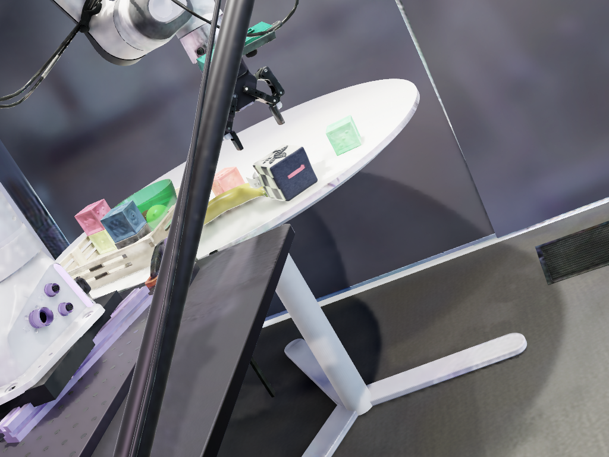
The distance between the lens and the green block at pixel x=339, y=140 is 4.4 feet.
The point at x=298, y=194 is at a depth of 4.0 feet.
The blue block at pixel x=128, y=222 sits 4.3 feet from the camera.
